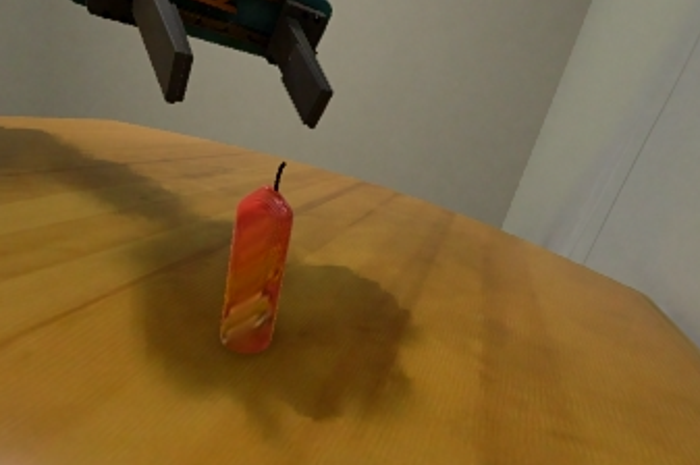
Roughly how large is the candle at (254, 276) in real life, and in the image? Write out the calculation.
Actual size ≈ 8.2 cm
Endpoints: (242, 352), (269, 185)
Apparent size = sqrt((269 - 242)^2 + (352 - 185)^2) = 169 px
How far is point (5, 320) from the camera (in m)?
0.176
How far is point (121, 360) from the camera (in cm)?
17.0
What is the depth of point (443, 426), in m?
0.178
